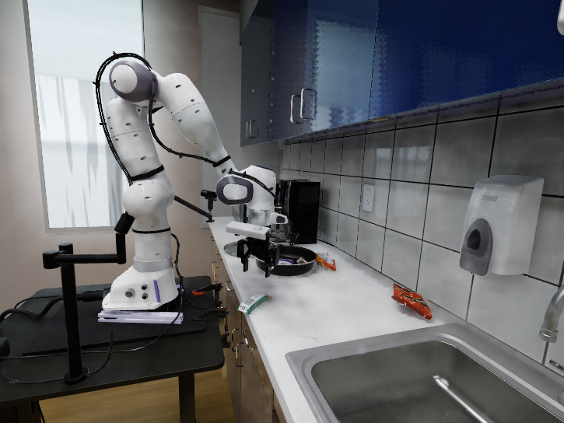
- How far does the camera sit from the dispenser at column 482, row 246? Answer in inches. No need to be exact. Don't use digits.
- twenty-nine inches
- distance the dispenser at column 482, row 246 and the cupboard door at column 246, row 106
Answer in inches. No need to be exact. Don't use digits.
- sixty-nine inches
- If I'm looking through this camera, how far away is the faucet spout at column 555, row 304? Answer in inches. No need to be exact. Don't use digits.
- eighteen inches
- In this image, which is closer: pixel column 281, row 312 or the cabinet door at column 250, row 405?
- pixel column 281, row 312
